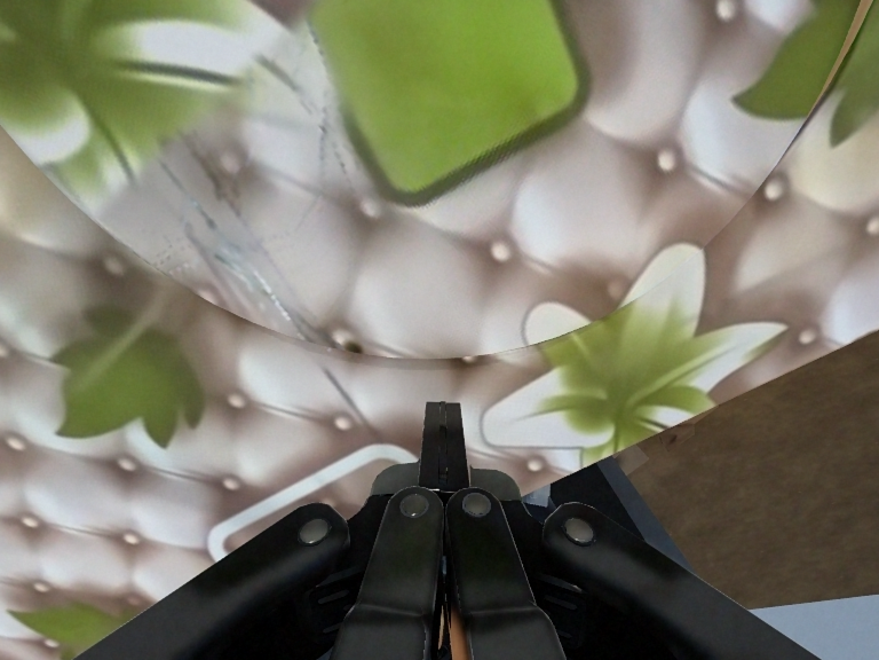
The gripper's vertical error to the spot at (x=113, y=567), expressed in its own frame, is 8.3 centimetres down.
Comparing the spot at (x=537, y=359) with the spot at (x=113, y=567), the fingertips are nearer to the spot at (x=537, y=359).
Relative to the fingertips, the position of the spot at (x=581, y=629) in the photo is lower.
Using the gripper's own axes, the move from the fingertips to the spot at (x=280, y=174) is 4.5 centimetres left, 7.9 centimetres up and 0.6 centimetres forward.
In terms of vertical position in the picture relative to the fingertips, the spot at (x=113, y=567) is further down.
